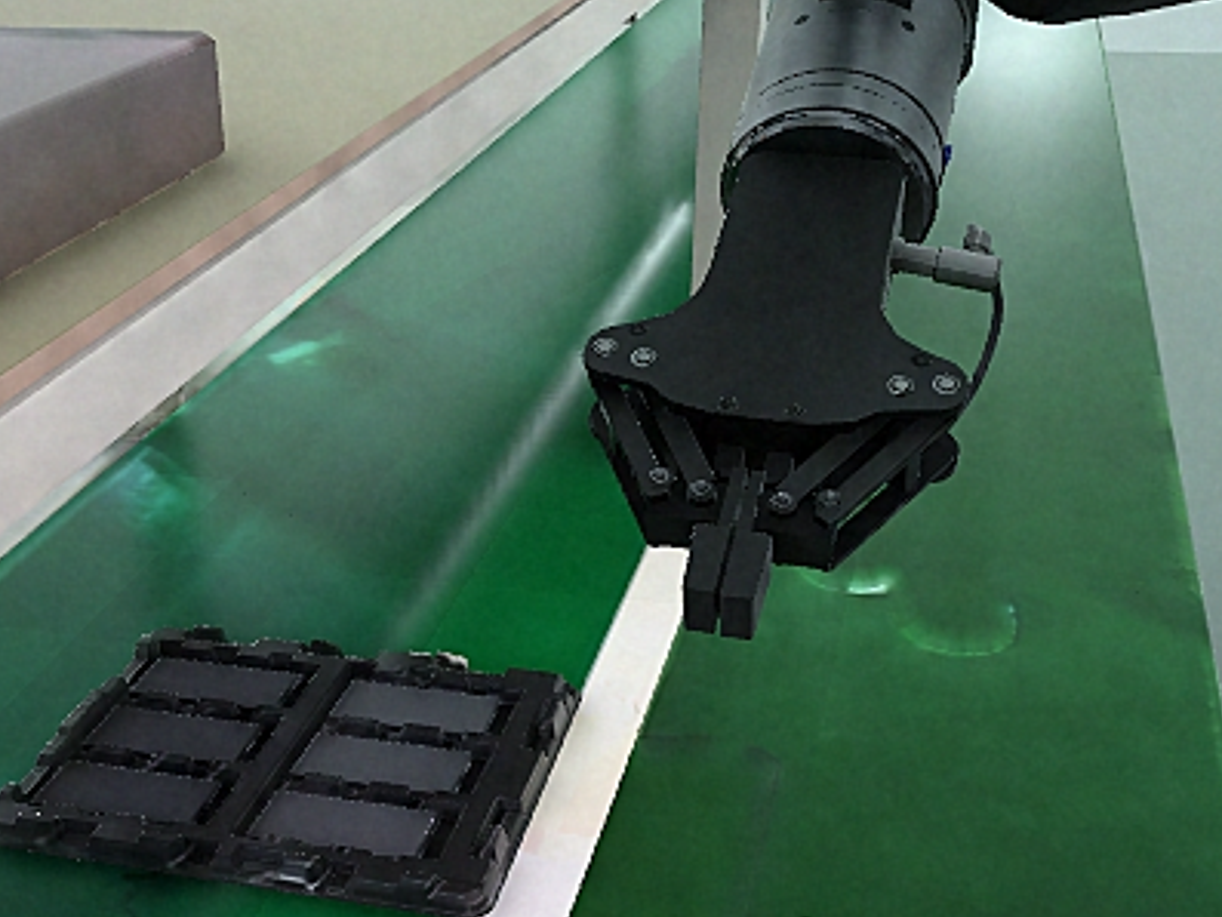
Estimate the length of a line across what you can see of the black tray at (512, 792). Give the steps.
True size ≈ 26.3 cm
Opposite edges: (62, 724), (538, 800)
Apparent size = √((538 - 62)² + (800 - 724)²) = 482 px
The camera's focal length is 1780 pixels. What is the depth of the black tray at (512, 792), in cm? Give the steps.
Distance = focal length × true size / apparent size = 1780 × 26.3 / 482 = 97.1 cm
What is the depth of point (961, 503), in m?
1.225
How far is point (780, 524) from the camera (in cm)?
39.9
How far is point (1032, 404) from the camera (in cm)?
138.8
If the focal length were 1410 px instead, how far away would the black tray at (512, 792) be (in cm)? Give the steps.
Distance = focal length × true size / apparent size = 1410 × 26.3 / 482 = 76.9 cm
